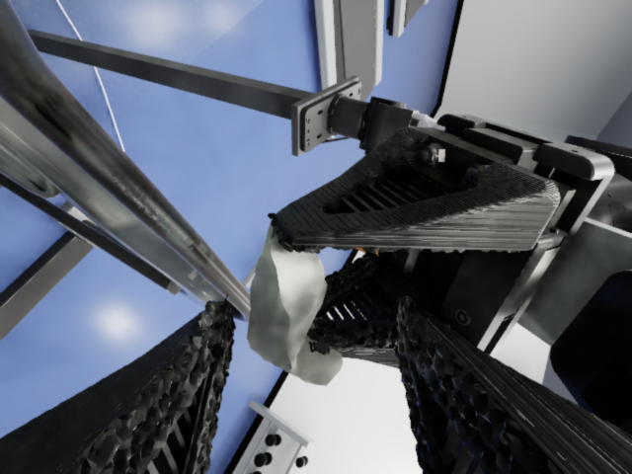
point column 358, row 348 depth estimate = 0.116 m
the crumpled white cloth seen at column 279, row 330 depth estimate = 0.089 m
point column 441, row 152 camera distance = 0.118 m
